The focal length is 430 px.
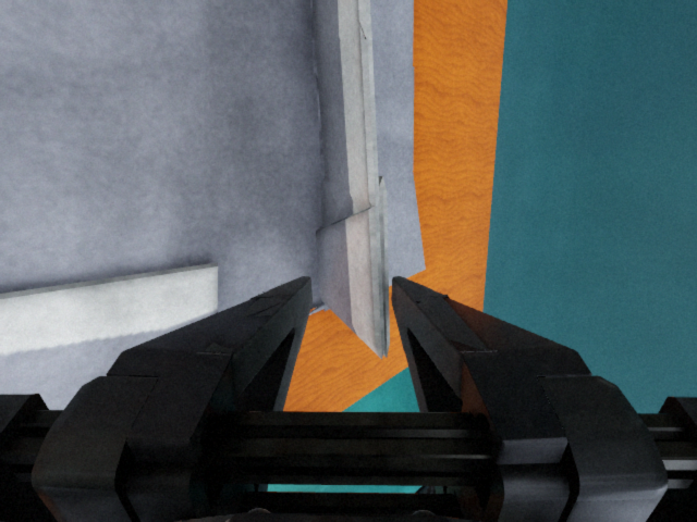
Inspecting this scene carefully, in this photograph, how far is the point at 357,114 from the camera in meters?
0.159

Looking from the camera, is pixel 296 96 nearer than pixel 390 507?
No

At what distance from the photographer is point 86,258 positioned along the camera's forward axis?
0.486 feet

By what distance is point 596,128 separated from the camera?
48.5 cm

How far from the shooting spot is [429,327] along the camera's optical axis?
0.363 ft

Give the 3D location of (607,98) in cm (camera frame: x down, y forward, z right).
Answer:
(-18.0, 47.6, 28.6)

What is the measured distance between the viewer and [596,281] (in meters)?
0.498

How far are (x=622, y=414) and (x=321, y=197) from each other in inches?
7.05

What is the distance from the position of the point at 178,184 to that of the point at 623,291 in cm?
49.3

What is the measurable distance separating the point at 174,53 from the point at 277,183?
0.226 ft

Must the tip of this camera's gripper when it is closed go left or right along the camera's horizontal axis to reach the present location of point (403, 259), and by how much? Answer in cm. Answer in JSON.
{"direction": "right", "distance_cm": 3.5}

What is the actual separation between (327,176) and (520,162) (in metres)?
0.390

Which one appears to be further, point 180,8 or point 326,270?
point 326,270

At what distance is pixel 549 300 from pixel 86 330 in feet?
1.674

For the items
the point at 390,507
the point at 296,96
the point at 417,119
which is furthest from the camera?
the point at 417,119

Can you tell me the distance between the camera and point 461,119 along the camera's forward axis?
1.148 ft

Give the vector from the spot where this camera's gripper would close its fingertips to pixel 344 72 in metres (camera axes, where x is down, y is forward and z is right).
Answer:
(-0.081, 0.006, -0.003)

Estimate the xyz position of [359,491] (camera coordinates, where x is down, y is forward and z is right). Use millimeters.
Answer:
(263, 491, 13)

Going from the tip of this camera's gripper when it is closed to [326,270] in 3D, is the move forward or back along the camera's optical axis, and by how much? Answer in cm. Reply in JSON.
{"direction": "forward", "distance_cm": 6.1}

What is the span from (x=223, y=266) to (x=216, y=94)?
7.3 cm

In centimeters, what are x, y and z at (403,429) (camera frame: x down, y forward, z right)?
(3.3, 8.5, 1.1)

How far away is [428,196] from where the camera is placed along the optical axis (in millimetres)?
329

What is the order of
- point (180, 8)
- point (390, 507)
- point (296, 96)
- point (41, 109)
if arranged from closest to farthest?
1. point (390, 507)
2. point (41, 109)
3. point (180, 8)
4. point (296, 96)

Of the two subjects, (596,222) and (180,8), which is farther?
(596,222)

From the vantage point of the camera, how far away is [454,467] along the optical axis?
0.263ft

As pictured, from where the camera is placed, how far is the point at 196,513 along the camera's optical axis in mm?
76

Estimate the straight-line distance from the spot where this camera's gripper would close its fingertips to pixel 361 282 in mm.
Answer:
14
